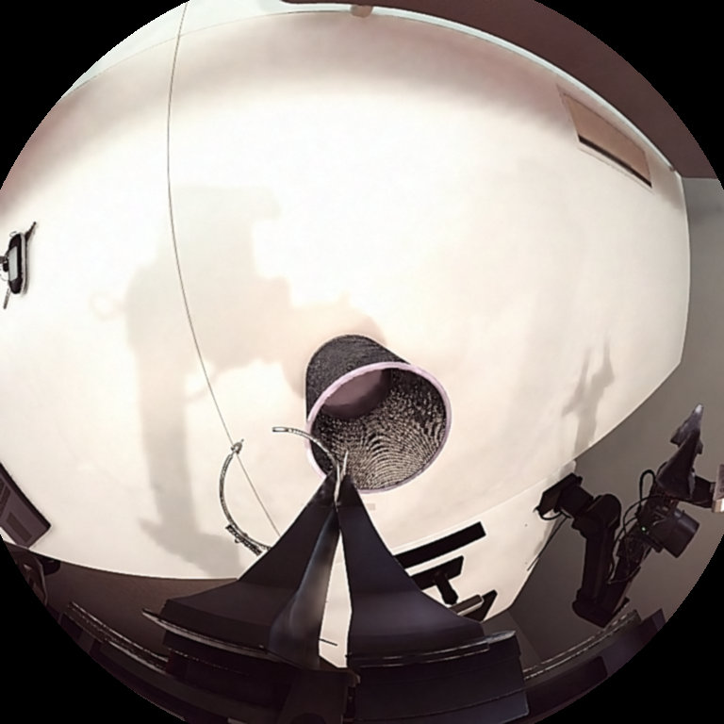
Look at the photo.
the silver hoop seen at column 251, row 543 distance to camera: 9 centimeters
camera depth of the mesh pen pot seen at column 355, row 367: 15 centimeters
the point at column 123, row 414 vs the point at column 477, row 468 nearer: the point at column 123, row 414
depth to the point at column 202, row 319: 20 centimeters
